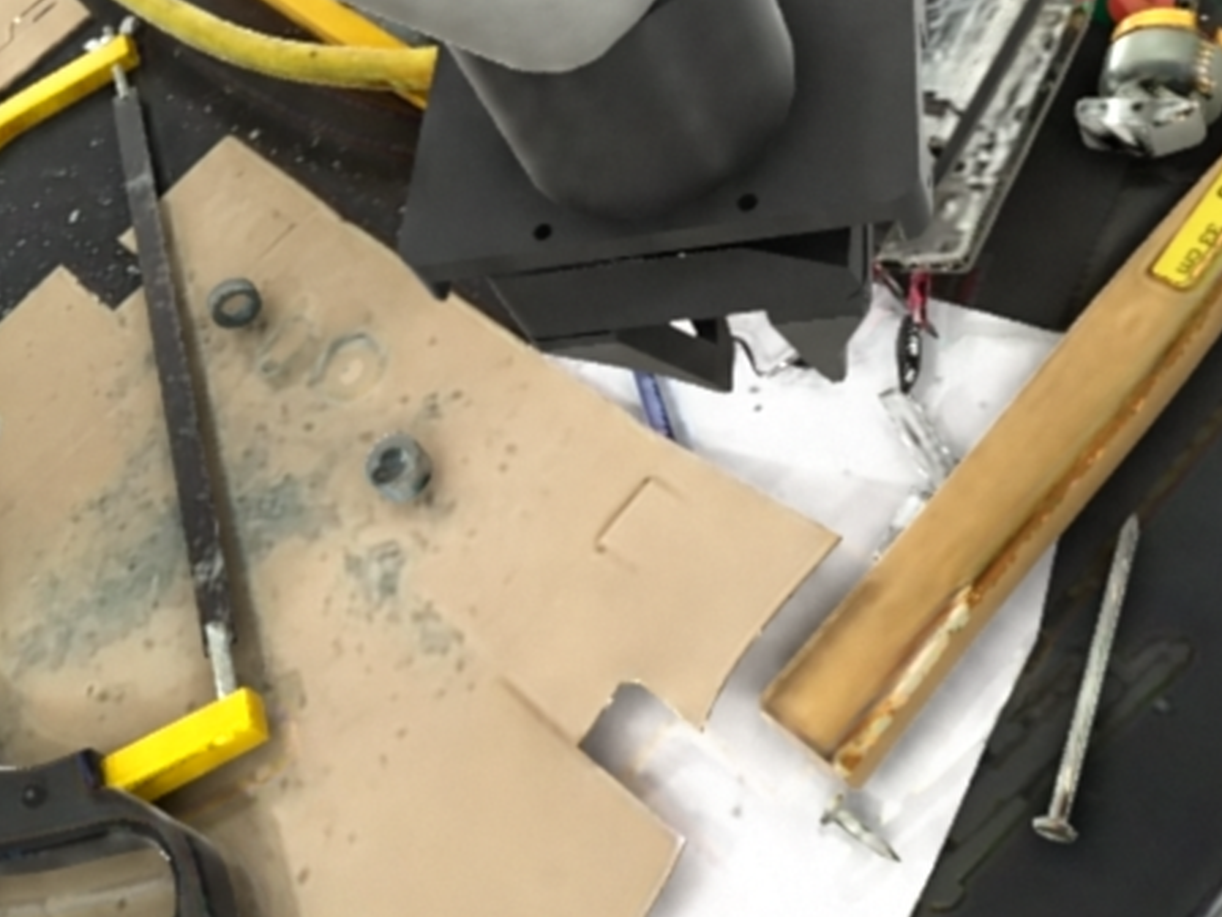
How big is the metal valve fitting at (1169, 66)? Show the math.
Physical size ≈ 4.4 cm
Edges: (1125, 152), (1197, 14)
Size in the image = sqrt((1197 - 1125)^2 + (152 - 14)^2) = 156 px
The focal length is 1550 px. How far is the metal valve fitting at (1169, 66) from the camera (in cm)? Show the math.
Depth = focal length * physical size / size in the image = 1550 * 4.4 / 156 = 43.7 cm
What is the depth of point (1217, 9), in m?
0.497
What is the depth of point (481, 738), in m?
0.434
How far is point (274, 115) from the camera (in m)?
0.635
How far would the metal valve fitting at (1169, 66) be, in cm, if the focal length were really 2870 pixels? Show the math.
Depth = focal length * physical size / size in the image = 2870 * 4.4 / 156 = 80.9 cm
